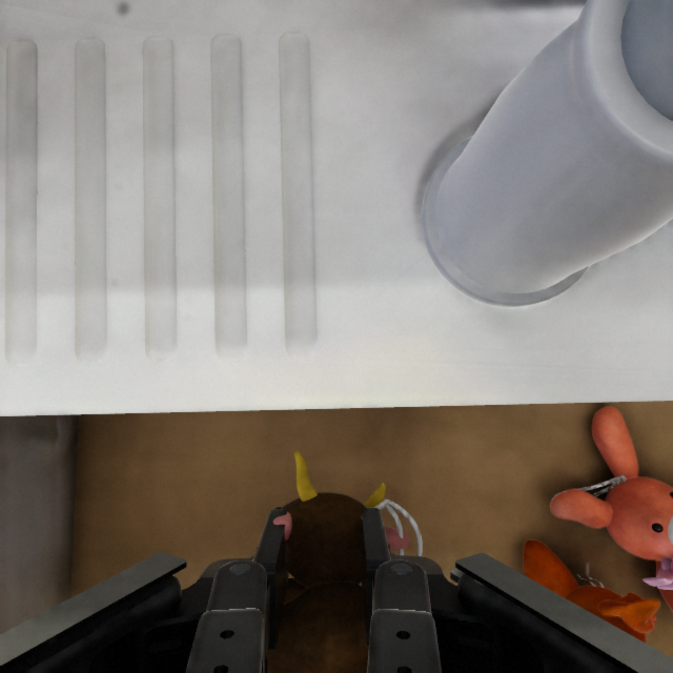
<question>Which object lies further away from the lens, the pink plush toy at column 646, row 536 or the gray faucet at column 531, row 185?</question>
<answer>pink plush toy</answer>
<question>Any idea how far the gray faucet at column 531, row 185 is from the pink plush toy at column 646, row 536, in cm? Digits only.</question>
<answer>17.4</answer>
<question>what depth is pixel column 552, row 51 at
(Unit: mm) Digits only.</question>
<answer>77</answer>
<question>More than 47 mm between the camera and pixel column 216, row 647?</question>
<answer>Yes.</answer>
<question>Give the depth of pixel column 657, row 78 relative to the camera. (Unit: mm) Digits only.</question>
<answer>60</answer>
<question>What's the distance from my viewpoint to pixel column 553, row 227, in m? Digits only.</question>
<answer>0.089</answer>
